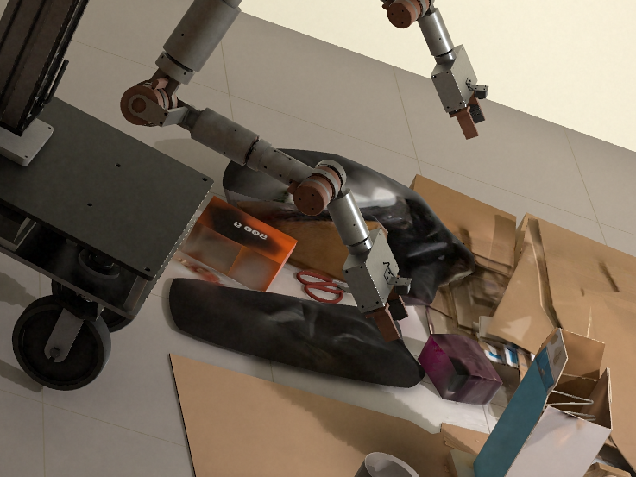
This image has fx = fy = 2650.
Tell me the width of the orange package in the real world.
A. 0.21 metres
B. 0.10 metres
A
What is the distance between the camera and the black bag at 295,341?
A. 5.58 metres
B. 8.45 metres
A
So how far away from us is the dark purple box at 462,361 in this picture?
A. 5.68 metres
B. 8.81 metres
A
